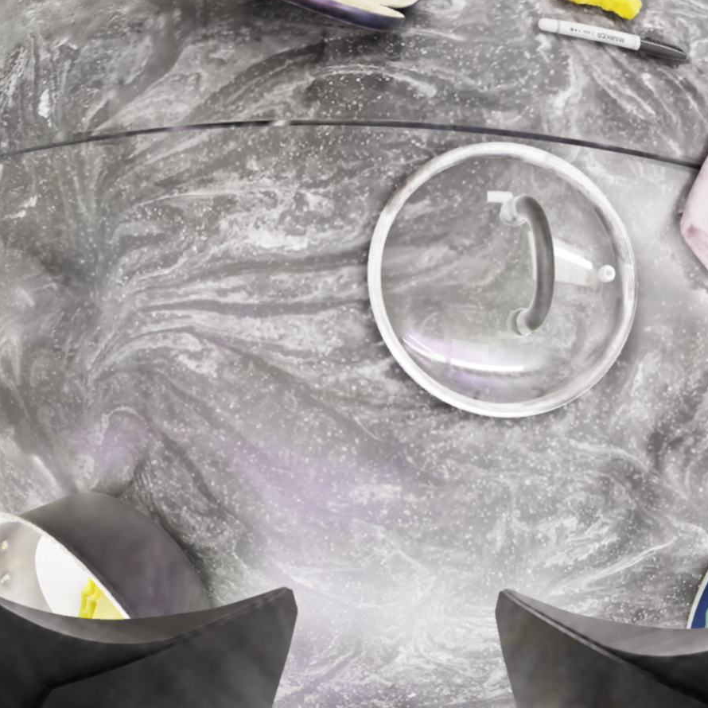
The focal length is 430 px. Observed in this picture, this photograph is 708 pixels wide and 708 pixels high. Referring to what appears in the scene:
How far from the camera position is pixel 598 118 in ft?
0.77

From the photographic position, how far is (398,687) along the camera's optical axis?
0.27 meters

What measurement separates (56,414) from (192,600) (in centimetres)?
17.3

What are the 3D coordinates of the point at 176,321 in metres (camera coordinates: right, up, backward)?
(-0.119, 0.019, -0.272)

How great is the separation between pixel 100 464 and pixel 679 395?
16.39 inches

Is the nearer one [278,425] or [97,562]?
[97,562]

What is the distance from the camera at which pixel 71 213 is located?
28.2 centimetres

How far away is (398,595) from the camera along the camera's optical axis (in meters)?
0.26

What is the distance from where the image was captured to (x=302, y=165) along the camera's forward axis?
26.0 centimetres

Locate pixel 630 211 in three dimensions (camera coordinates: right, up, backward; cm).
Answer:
(18.4, 9.2, -23.6)

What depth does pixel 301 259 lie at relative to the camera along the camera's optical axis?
26.2 centimetres

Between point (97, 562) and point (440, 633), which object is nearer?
point (97, 562)

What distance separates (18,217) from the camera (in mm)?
290

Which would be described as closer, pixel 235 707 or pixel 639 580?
pixel 235 707

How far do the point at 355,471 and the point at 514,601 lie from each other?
180 mm

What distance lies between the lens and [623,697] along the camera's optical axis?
36mm

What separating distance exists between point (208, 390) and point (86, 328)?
0.11 m
